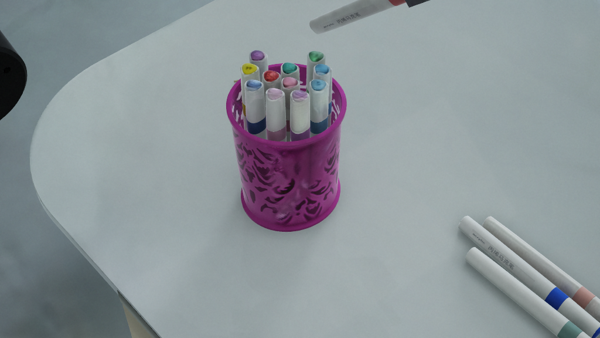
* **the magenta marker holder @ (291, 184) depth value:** 61.1 centimeters
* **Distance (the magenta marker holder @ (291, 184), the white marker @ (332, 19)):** 12.0 centimeters
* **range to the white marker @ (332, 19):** 59.6 centimeters
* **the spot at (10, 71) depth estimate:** 46.5 centimeters
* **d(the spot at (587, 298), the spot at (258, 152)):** 25.1 centimeters
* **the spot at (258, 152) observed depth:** 59.1 centimeters
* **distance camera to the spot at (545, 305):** 58.9 centimeters
